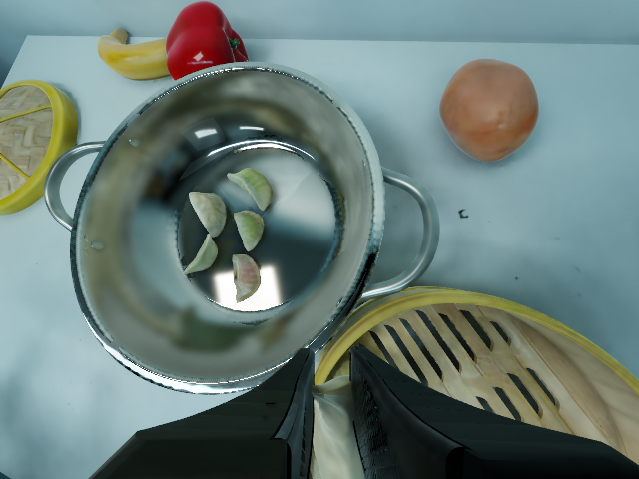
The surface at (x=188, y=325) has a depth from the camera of 8 in.
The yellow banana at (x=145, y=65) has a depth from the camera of 11 in.
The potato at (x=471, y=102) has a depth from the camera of 7 in.
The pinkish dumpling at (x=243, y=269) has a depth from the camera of 8 in.
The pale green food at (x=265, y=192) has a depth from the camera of 9 in.
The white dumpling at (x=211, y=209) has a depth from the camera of 9 in.
